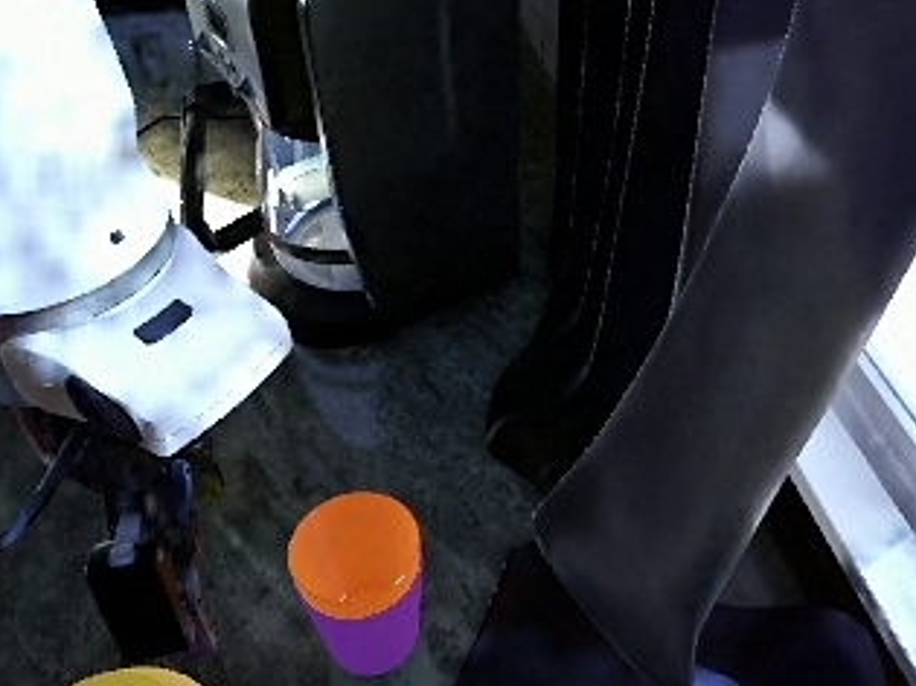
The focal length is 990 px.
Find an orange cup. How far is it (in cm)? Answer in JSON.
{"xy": [373, 536], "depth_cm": 63.0}
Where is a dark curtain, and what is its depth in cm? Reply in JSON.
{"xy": [757, 175], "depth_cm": 42.7}
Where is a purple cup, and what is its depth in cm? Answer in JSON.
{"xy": [388, 640], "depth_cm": 59.4}
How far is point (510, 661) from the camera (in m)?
0.631
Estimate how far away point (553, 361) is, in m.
0.818
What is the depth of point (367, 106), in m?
0.723
